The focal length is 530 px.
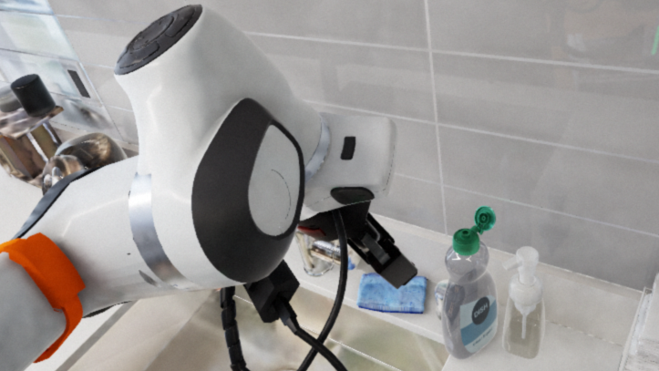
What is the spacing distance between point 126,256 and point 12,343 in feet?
0.236

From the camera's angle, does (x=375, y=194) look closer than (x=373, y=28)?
Yes

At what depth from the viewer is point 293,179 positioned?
335mm

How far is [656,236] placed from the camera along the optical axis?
23.88 inches

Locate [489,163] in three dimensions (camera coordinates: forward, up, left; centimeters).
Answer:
(67.4, 2.8, -20.3)

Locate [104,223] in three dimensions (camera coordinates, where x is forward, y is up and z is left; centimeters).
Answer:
(31.7, -2.3, 13.4)

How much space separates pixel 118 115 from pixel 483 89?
0.842 m

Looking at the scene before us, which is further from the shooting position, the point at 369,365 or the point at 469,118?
the point at 369,365

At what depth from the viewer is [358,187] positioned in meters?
0.389

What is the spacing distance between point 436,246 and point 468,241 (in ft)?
0.586

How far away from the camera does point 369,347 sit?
3.148ft

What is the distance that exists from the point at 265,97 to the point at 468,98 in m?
0.351

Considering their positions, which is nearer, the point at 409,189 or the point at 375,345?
the point at 409,189

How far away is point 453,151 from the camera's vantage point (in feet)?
2.280

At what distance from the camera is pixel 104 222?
0.317 metres

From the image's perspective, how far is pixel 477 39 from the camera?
1.888 feet

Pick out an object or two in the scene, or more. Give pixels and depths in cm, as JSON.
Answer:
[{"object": "dish soap bottle", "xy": [479, 319], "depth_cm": 71.4}, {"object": "clear pump soap bottle", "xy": [524, 340], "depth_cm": 71.1}]

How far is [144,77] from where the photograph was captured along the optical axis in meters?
0.310
